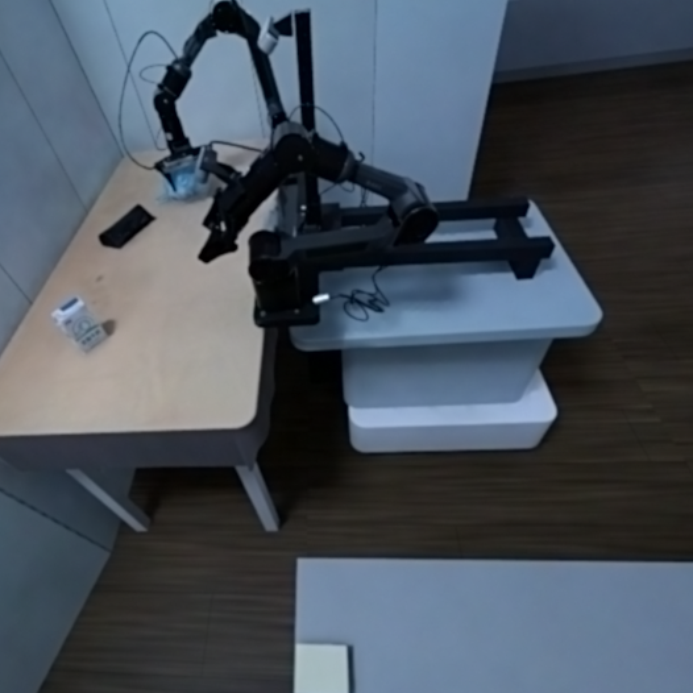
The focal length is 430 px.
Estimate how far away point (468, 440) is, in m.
1.371
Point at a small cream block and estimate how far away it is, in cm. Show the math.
Pixel: (311, 667)
Edge pixels: (295, 671), (347, 671)
Apparent size = 347 - 295 = 52 px
Actual size ≈ 6.3 cm
Depth = focal length × actual size / apparent size = 430 × 6.3 / 52 = 52.1 cm
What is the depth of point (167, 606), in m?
1.271
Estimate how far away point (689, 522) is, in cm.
124.1
